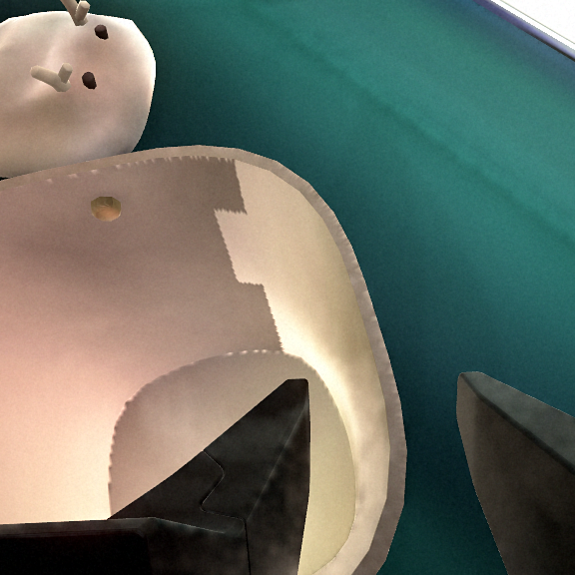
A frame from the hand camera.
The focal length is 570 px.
Prompt: What distance along the pointing axis separates the jaws from the spot at (344, 508)?
1) 0.089 meters 2) 0.030 meters 3) 0.154 meters 4) 0.051 meters
Response: 1

Prompt: In this picture, the spot at (113, 283) is left of the gripper or right?
1) left 2) right
Response: 1

Prompt: Is the gripper's aim off the spot at (344, 508) by no more than 0.04 meters?
1) Yes 2) No
Response: 2

Prompt: how far ahead of the gripper tips is the spot at (113, 283) along its axis
1) 0.034 meters 2) 0.064 meters
Response: 2

